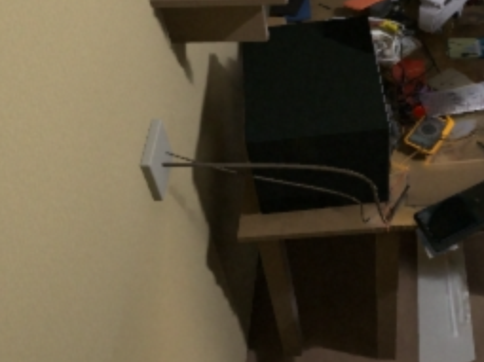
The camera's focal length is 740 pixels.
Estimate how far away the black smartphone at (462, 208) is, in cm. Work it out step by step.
Real size ≈ 7.7 cm
Edge pixels: (455, 194), (472, 227)
Apparent size = √((472 − 455)² + (227 − 194)²) = 37 px
Distance = focal length × real size / apparent size = 740 × 7.7 / 37 = 154.0 cm
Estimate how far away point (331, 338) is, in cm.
210.3
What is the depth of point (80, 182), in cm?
94.3
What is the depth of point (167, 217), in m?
1.330
